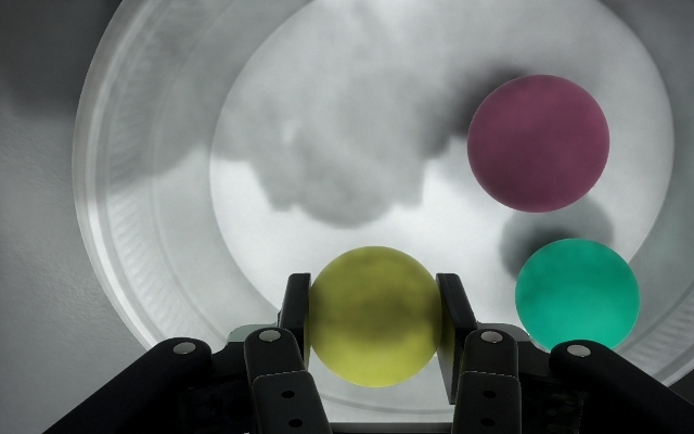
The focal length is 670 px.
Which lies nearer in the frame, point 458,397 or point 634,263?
point 458,397

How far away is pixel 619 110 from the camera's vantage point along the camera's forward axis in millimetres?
212

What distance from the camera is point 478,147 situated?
0.188 m

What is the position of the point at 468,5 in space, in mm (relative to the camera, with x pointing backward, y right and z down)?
(-194, 35, -61)

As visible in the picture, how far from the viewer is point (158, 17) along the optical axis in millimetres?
172

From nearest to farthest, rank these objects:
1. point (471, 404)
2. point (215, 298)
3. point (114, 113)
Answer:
point (471, 404) → point (114, 113) → point (215, 298)

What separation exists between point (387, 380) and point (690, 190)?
0.404ft

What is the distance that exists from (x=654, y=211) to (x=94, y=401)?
0.191 metres

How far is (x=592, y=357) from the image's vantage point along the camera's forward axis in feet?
0.481

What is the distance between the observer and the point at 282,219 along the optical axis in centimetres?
23.3

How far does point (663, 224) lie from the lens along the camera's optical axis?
234 millimetres

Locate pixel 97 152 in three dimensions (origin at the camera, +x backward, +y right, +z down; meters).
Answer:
(-0.190, -0.071, -0.018)

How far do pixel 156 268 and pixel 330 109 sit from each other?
77 millimetres

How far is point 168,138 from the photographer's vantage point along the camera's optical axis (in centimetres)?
20.2

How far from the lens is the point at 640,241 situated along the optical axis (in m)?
0.241

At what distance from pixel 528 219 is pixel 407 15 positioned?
0.280 feet

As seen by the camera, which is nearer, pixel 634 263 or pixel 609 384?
pixel 609 384
